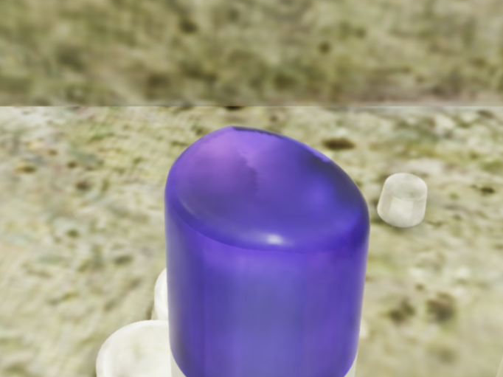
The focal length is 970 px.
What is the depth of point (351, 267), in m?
0.15
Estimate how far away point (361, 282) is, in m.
0.16
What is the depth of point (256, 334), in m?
0.15
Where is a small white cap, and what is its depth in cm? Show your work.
Position in the image: (406, 206)
Opposite edges: (398, 227), (406, 173)
Size in pixels = √((406 − 398)² + (227 − 173)²) = 55 px
Real size ≈ 1.8 cm
Distance from the camera = focal length × real size / size in pixels = 970 × 1.8 / 55 = 31.7 cm
